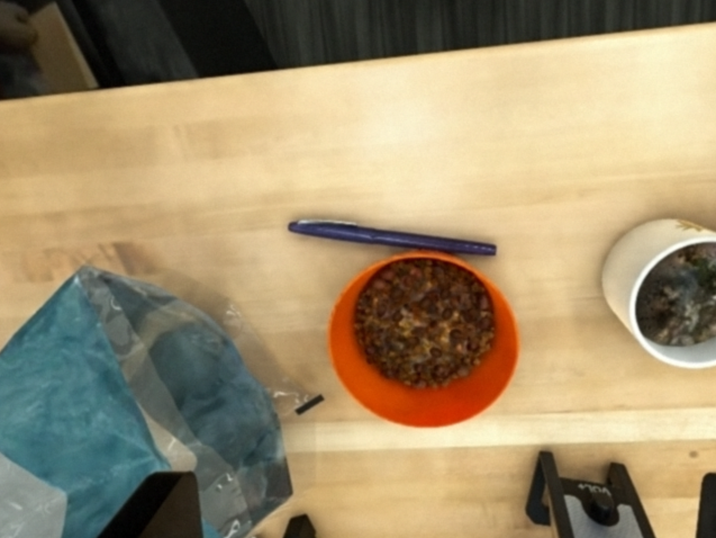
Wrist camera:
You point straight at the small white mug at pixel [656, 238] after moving 14.2 centimeters to the right and 1.4 centimeters up.
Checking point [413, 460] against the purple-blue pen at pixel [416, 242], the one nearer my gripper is the purple-blue pen at pixel [416, 242].
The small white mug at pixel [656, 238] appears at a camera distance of 28.2 centimeters.
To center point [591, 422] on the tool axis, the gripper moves 13.1 centimeters to the right and 13.5 centimeters down.
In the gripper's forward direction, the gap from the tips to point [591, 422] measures 24.2 centimeters.
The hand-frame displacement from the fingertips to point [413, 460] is 0.3 centimeters to the left, 17.6 centimeters down and 25.5 centimeters forward.
